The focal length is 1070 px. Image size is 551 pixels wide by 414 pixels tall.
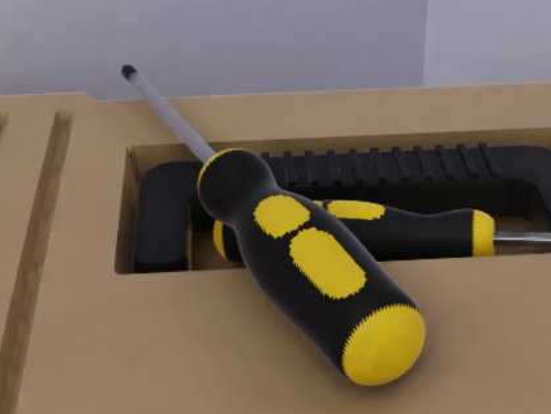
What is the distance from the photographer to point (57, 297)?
31.5 cm

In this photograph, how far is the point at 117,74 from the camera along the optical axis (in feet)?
1.71

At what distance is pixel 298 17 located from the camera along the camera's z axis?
1.881 feet

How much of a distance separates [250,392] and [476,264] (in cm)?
8.6

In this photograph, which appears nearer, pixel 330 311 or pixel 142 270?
pixel 330 311

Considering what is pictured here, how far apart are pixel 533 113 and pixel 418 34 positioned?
0.742 ft

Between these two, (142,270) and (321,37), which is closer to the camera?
(142,270)

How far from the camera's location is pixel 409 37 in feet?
2.04

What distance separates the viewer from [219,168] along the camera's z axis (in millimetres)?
330

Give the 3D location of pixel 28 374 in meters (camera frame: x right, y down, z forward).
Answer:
(-0.067, 0.045, 0.288)

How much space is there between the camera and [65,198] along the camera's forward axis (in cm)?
35.9

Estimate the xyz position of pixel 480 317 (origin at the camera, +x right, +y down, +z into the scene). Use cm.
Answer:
(5.8, 3.1, 30.5)

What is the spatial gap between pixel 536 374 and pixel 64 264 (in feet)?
0.47

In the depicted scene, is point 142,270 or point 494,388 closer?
point 494,388

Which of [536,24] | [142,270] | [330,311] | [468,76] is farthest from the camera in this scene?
[468,76]

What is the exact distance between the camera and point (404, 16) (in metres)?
0.61

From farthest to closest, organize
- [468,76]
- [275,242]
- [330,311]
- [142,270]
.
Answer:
[468,76]
[142,270]
[275,242]
[330,311]

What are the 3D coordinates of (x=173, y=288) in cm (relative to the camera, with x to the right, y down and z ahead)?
(-3.0, 2.4, 31.8)

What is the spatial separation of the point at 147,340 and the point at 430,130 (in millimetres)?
150

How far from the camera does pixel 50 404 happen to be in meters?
0.28

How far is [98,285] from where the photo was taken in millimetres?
319

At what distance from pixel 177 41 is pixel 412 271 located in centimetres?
25.0

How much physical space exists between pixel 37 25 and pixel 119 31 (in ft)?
0.14
